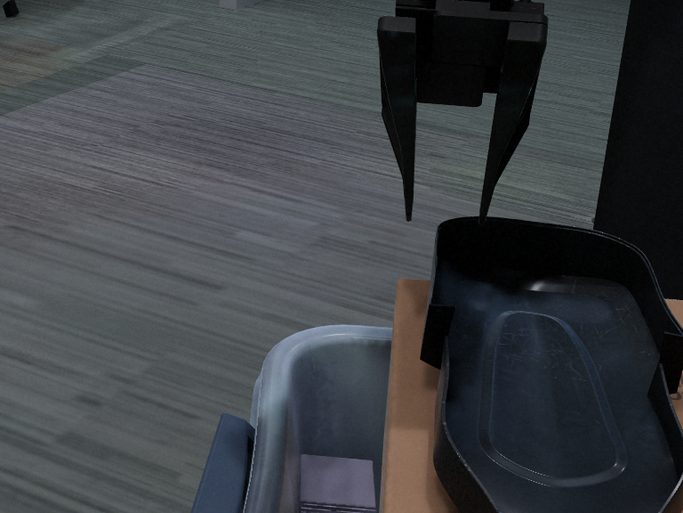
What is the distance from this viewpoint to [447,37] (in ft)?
2.061

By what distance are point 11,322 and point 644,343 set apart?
140.5 cm

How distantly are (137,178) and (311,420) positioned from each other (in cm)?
173.2

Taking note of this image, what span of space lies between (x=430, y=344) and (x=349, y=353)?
196 mm

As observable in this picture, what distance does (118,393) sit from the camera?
1.715 meters

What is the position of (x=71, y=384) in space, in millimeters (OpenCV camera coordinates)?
(-410, 194, 1730)

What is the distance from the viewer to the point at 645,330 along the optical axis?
700 mm

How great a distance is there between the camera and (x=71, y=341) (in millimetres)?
1844

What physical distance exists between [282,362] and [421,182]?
1.800 meters

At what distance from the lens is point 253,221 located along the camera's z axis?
2314 mm

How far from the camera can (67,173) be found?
2491 mm

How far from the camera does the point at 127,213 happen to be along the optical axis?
91.14 inches

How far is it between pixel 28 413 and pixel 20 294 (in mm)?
378

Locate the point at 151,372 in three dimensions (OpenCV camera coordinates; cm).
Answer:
(-29.5, 18.1, 177.2)

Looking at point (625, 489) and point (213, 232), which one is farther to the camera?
point (213, 232)

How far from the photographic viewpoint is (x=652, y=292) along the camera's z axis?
27.58 inches

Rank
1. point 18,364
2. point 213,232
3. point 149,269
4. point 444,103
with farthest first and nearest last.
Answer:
point 213,232
point 149,269
point 18,364
point 444,103

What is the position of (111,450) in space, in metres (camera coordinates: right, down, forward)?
(-0.320, 0.269, 1.584)

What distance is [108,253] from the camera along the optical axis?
2.143 meters

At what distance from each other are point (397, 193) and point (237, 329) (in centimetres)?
70.1

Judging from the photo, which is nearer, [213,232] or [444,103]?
[444,103]

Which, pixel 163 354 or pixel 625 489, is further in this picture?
pixel 163 354

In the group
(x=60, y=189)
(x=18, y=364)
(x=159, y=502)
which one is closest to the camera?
(x=159, y=502)
